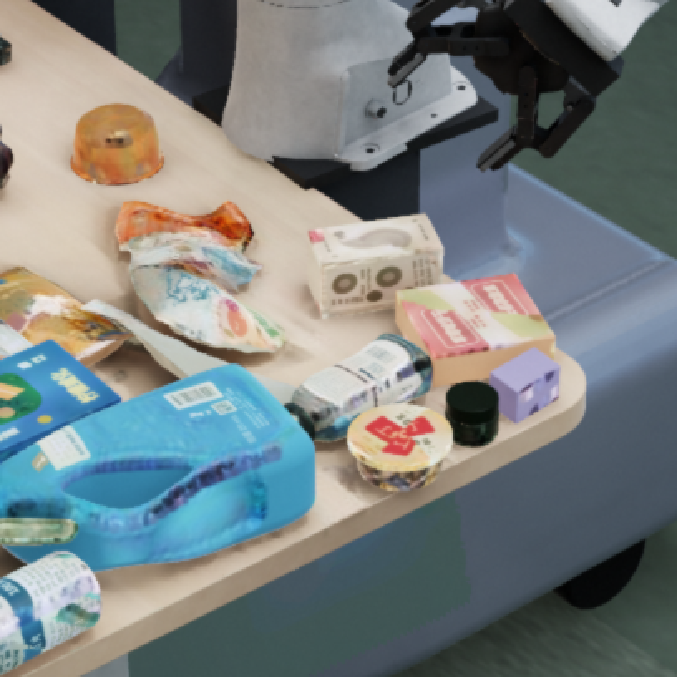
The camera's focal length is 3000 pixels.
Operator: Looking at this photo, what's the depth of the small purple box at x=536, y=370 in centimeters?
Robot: 222
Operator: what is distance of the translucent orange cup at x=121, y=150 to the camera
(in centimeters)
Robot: 248
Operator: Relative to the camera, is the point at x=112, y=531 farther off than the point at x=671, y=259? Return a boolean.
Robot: false
